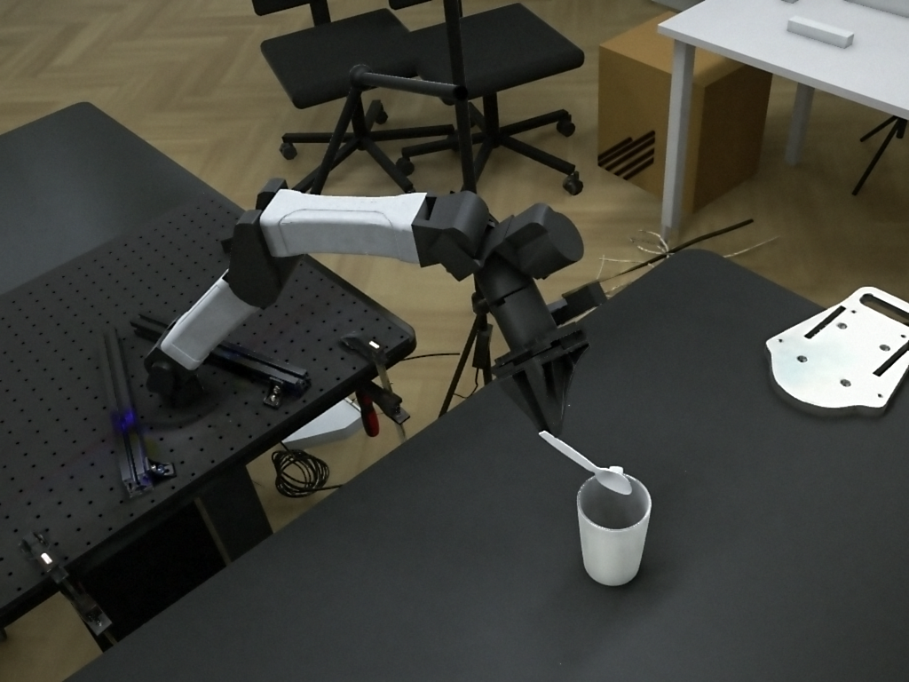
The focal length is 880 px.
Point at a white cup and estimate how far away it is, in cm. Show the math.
Location: (606, 550)
Edges: (614, 466), (614, 585)
Span in the image = 585 - 466 = 119 px
True span: about 14.5 cm
Depth = focal length * true span / span in the image = 880 * 14.5 / 119 = 107.2 cm
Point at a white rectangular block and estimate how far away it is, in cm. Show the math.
Location: (844, 36)
Edges: (788, 22), (853, 41)
Span in the image = sqrt((853 - 788)^2 + (41 - 22)^2) = 68 px
True span: about 16.3 cm
Depth = focal length * true span / span in the image = 880 * 16.3 / 68 = 210.9 cm
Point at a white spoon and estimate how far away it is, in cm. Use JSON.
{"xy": [616, 480], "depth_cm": 97.5}
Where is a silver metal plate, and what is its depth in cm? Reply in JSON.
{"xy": [873, 338], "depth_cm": 131.6}
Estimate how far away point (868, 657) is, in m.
0.987
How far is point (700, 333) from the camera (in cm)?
138.9
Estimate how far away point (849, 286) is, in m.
2.536
